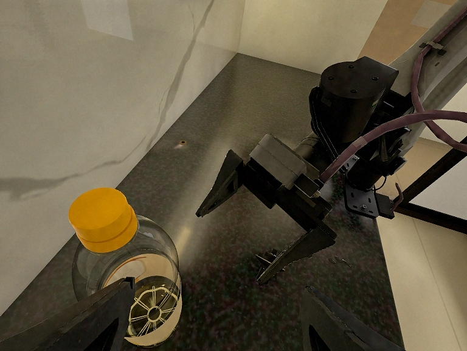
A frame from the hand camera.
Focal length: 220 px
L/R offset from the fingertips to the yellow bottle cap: Left 69 millimetres
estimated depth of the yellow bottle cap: 115 millimetres
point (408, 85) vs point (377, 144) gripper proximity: Point (377, 144)
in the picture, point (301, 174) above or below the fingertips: Above
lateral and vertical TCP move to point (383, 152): Right 190 millimetres; up 26 millimetres
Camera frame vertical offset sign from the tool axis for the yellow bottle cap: Up
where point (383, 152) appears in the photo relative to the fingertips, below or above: Above
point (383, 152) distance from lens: 262 millimetres
